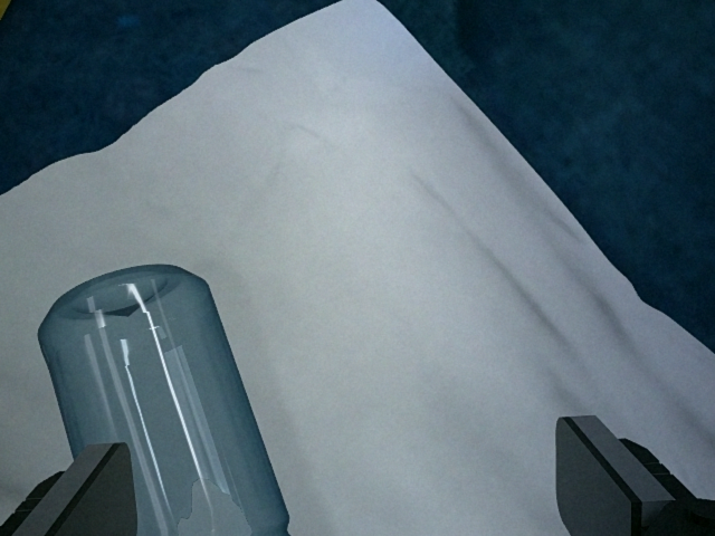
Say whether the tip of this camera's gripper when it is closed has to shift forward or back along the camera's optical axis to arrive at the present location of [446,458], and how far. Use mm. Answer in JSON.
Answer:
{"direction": "forward", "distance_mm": 135}

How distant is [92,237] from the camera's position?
31.4cm

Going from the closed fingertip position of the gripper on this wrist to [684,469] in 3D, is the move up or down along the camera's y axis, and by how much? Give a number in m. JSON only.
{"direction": "down", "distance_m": 0.041}

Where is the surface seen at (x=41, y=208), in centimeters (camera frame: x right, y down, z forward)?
(-14.2, -2.7, 31.9)

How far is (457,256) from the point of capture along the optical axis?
1.027ft

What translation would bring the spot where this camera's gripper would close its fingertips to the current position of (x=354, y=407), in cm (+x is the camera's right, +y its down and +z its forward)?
(0.1, 1.6, 14.2)

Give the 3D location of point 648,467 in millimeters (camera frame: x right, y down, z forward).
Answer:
(51, 35, 125)

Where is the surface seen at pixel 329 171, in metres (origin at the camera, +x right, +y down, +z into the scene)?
(-0.013, -0.045, 0.329)

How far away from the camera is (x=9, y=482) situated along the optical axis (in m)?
0.283

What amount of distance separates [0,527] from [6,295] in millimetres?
216

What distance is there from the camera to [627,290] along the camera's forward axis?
30.6cm

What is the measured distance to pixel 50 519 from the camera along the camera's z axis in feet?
0.358

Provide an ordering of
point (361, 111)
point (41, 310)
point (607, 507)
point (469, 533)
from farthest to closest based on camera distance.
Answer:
1. point (361, 111)
2. point (41, 310)
3. point (469, 533)
4. point (607, 507)

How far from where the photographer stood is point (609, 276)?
0.307 meters

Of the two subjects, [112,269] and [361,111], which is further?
[361,111]

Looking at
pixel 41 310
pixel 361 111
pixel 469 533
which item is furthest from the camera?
pixel 361 111

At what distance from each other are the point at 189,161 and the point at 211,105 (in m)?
0.032

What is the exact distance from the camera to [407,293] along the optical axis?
1.002 feet

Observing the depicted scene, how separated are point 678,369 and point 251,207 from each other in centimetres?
19.7

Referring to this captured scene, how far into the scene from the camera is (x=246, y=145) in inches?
13.02

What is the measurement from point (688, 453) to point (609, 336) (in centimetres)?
5.6

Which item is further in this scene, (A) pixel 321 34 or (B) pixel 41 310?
(A) pixel 321 34

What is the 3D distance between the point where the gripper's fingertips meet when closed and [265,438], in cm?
14.5

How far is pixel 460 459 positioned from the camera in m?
0.284

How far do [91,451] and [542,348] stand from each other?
0.686ft

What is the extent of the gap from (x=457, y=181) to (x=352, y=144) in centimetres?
5.2

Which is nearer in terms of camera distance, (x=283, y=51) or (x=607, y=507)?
(x=607, y=507)
